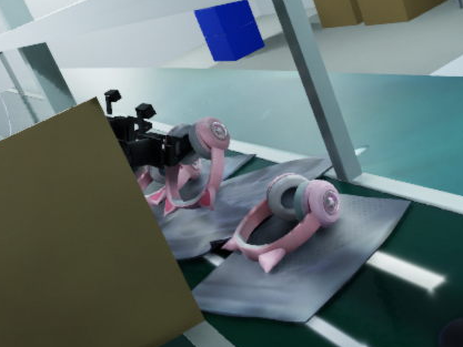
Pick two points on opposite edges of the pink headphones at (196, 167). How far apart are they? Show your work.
Actual size ≈ 18.9 cm
Opposite edges: (195, 209), (199, 119)
Size in pixels = √((199 − 195)² + (209 − 119)²) = 90 px
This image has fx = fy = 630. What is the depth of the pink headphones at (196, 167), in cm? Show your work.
Distance = focal length × actual size / size in pixels = 630 × 18.9 / 90 = 132.3 cm
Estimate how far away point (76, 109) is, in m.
0.879
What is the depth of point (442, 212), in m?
1.038
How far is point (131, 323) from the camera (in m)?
0.976
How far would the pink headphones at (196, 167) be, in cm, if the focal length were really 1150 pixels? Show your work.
Distance = focal length × actual size / size in pixels = 1150 × 18.9 / 90 = 241.5 cm
